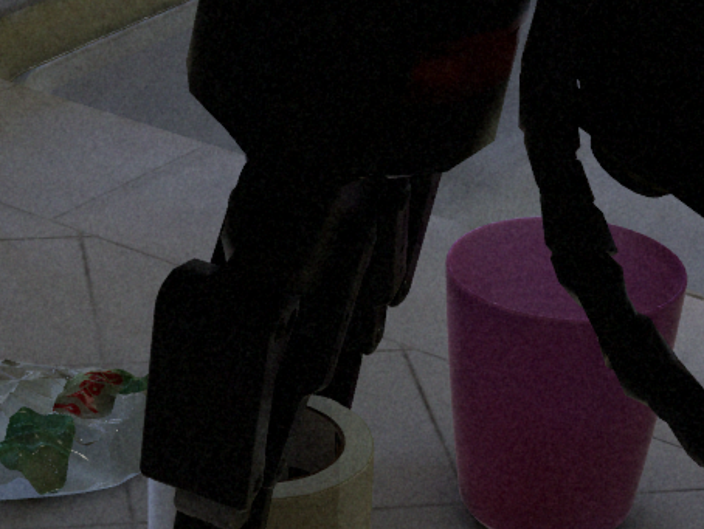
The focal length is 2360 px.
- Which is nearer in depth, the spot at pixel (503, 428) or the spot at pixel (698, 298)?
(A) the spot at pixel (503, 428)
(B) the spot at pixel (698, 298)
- A
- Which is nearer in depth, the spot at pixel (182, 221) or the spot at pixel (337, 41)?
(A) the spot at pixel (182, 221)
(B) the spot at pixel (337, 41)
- B
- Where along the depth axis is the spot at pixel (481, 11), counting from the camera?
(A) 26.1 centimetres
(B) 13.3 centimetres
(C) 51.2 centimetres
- C
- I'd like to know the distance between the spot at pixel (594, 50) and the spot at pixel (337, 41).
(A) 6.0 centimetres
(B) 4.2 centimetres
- A
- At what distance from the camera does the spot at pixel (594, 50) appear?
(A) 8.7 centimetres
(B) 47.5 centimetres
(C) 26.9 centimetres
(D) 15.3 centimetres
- B
